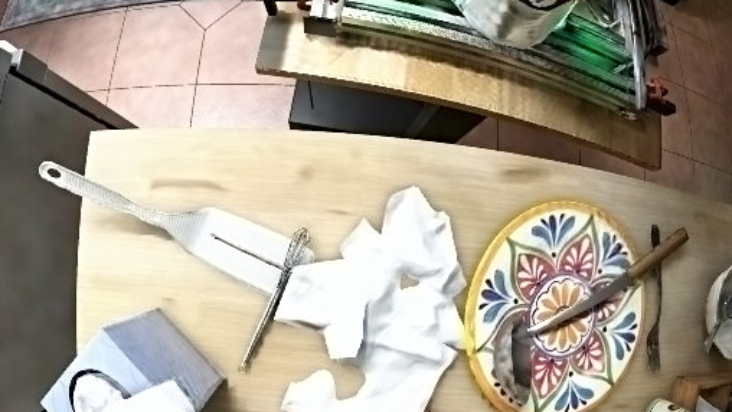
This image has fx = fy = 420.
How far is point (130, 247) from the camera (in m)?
0.45
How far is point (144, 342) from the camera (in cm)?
36.4
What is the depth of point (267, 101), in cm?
135.4
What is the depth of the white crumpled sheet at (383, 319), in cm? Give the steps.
Physical span ≈ 19.8 cm
Edges: (297, 266), (451, 361)
Span in pixels = √((451 − 297)² + (361 − 266)²) = 181 px
Depth = focal length × physical span / span in pixels = 420 × 19.8 / 181 = 45.9 cm
